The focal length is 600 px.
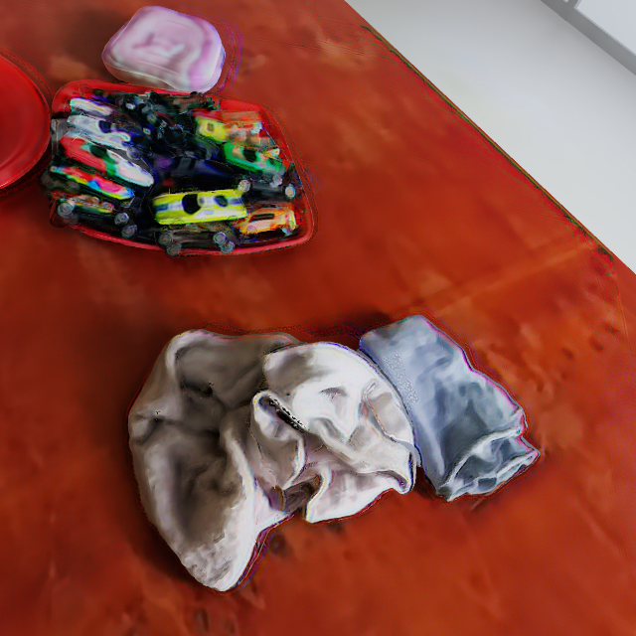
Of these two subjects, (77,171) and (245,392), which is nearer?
(245,392)

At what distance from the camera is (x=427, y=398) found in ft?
1.489

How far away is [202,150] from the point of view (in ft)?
1.672

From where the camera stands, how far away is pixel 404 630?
0.360 meters

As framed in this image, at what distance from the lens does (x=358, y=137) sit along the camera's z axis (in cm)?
67.7

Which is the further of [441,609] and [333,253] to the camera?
[333,253]

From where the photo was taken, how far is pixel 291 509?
1.238 feet

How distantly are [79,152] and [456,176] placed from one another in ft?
1.377

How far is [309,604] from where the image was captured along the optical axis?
1.152 ft

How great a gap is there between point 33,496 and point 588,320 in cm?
51.9

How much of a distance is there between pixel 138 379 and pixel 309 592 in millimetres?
175

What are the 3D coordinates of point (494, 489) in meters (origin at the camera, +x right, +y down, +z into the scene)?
(0.127, 0.124, 0.433)

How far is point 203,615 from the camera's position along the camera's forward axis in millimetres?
330

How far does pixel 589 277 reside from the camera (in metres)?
0.654

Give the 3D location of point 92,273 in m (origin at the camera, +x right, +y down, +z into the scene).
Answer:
(-0.167, -0.033, 0.445)

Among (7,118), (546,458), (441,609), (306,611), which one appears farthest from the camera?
(7,118)

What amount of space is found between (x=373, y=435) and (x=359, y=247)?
0.215m
